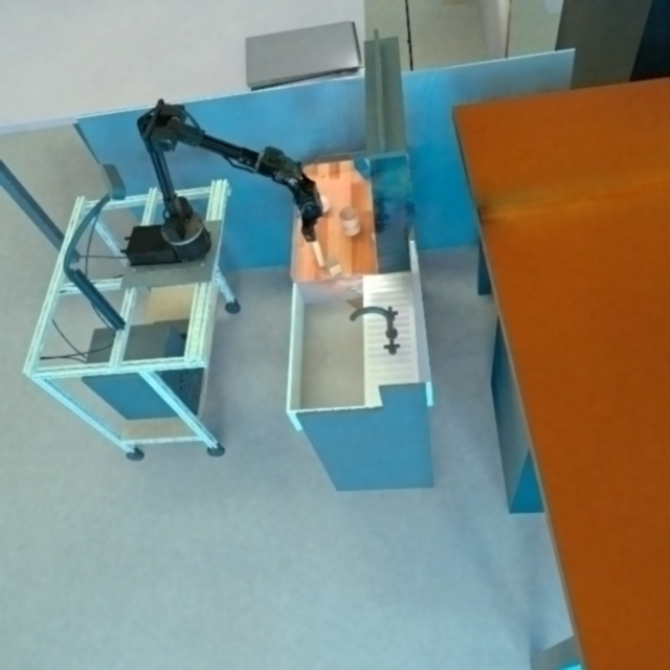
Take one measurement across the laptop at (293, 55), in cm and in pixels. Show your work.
Actual span ≈ 30.8 cm
Edge pixels: (246, 65), (358, 42)
Apparent span = sqrt((358 - 246)^2 + (65 - 42)^2) = 114 px
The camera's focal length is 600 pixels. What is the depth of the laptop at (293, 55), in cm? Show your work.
Depth = focal length * actual span / apparent span = 600 * 30.8 / 114 = 162.1 cm
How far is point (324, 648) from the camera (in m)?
1.503
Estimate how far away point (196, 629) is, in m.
1.576
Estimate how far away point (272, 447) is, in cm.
180.9
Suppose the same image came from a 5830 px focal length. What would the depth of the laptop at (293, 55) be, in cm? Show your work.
Depth = focal length * actual span / apparent span = 5830 * 30.8 / 114 = 1575.1 cm
